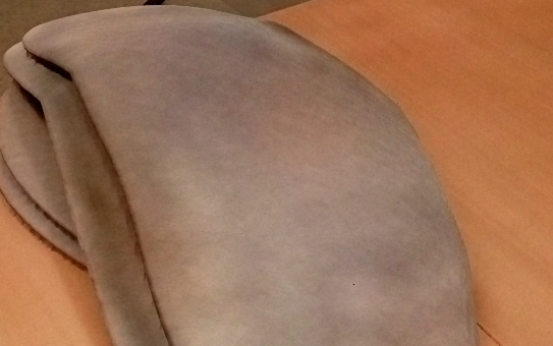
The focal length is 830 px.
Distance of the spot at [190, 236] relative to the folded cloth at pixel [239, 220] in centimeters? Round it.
1
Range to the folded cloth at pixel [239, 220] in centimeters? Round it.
15
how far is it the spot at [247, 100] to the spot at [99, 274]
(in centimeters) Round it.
5
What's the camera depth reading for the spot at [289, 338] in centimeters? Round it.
14
